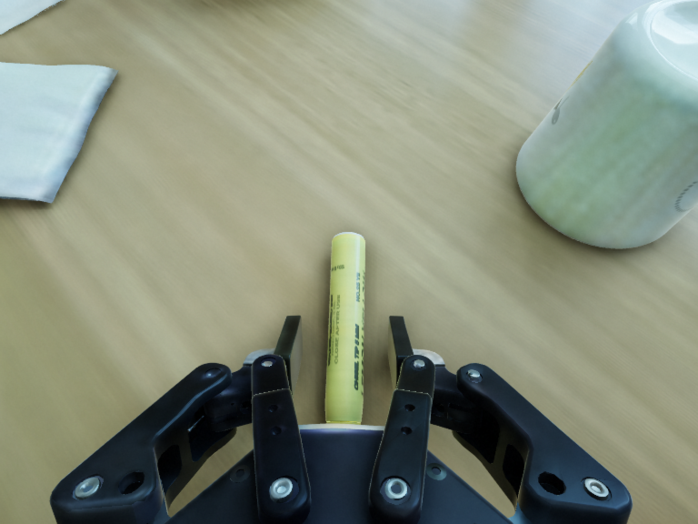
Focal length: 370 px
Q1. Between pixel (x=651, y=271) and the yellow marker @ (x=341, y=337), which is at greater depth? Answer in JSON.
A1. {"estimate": "pixel (x=651, y=271)"}

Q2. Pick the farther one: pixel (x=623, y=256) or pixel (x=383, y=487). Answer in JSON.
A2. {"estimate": "pixel (x=623, y=256)"}

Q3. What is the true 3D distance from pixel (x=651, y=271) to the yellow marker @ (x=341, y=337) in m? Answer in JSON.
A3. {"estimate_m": 0.176}

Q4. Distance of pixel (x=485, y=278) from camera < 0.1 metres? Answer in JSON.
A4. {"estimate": false}

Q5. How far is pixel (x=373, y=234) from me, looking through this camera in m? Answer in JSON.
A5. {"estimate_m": 0.216}

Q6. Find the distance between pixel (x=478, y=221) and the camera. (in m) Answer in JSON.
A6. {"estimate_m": 0.220}

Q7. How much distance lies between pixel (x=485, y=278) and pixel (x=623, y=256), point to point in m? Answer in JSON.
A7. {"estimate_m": 0.081}

